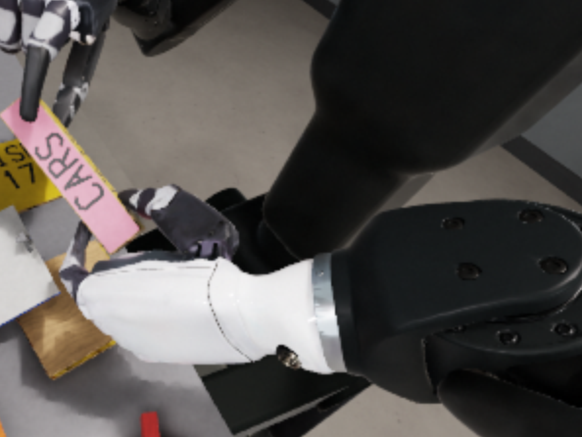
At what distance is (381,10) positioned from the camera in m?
0.38

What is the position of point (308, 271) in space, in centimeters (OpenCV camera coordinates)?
(0.3, 2.3, 19.2)

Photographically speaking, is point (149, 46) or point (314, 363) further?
point (149, 46)

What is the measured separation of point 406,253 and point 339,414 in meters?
1.26

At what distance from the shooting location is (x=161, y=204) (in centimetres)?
24.1

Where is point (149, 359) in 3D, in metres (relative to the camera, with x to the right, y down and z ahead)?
(-0.088, 0.087, 0.243)

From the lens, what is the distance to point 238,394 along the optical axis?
599mm

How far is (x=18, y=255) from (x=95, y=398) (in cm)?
14.3

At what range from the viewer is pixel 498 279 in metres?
0.16

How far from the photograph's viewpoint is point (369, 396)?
1389 millimetres

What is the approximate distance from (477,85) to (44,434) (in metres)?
0.43

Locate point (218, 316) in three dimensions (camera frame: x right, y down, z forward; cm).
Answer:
(-3.5, 4.5, 19.0)

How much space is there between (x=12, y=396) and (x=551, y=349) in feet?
1.16

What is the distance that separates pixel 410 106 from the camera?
1.291 ft

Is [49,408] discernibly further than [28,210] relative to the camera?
No

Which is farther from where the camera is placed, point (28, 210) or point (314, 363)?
point (28, 210)

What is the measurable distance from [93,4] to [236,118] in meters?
1.84

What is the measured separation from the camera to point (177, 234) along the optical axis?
0.737 feet

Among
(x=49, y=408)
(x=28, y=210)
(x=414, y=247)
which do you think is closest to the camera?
(x=414, y=247)

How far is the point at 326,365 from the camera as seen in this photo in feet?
0.62

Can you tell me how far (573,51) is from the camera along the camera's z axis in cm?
35.0

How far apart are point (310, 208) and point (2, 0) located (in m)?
0.39

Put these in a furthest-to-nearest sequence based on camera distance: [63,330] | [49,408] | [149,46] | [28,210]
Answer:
[149,46]
[28,210]
[63,330]
[49,408]
